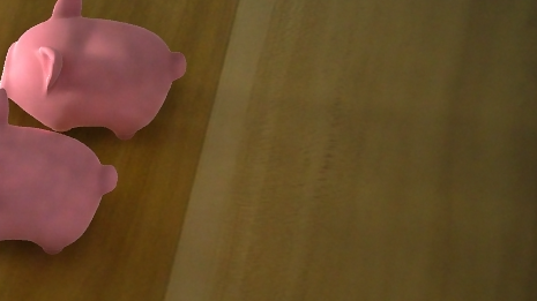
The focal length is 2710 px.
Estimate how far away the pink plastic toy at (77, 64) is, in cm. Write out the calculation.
Physical size ≈ 4.1 cm
Edges: (27, 30), (155, 116)
Size in the image = √((155 - 27)² + (116 - 30)²) = 154 px
Depth = focal length × physical size / size in the image = 2710 × 4.1 / 154 = 72.1 cm
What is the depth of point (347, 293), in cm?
70.1
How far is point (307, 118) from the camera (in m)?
0.748
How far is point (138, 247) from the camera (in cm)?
70.5
